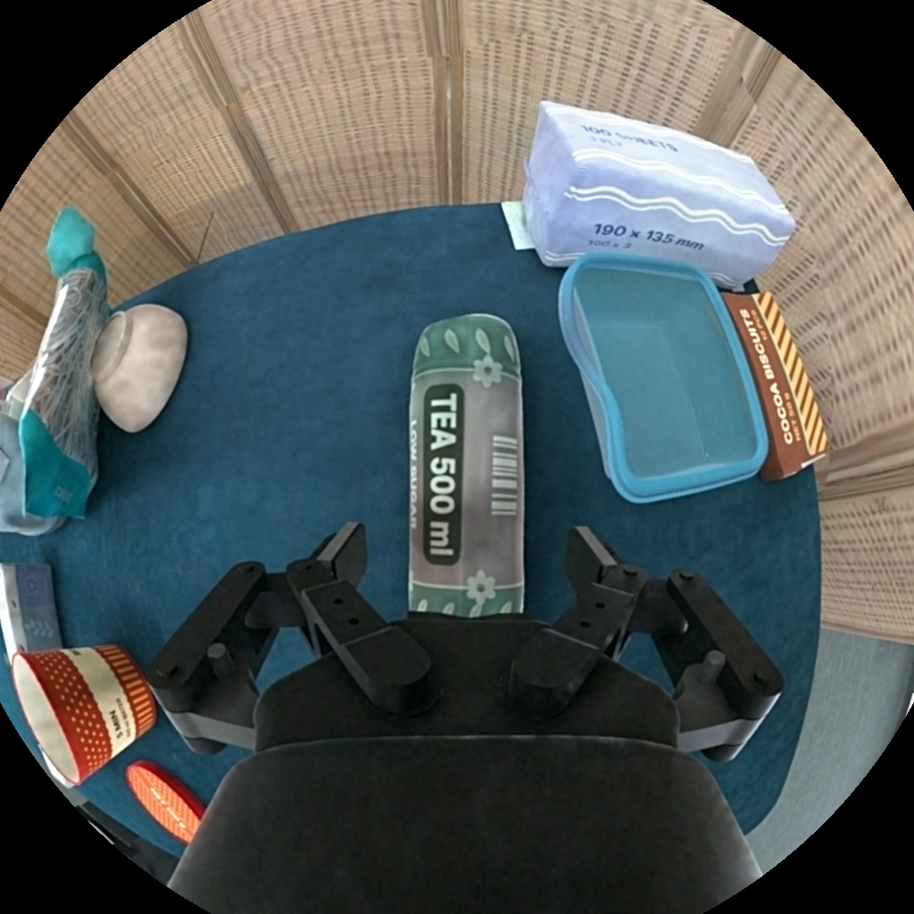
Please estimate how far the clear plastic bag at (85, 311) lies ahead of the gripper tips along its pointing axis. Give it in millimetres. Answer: About 19 millimetres.
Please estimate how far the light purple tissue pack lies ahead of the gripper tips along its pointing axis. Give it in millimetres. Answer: About 41 millimetres.
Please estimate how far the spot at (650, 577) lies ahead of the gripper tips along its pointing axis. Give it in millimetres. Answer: About 43 millimetres.
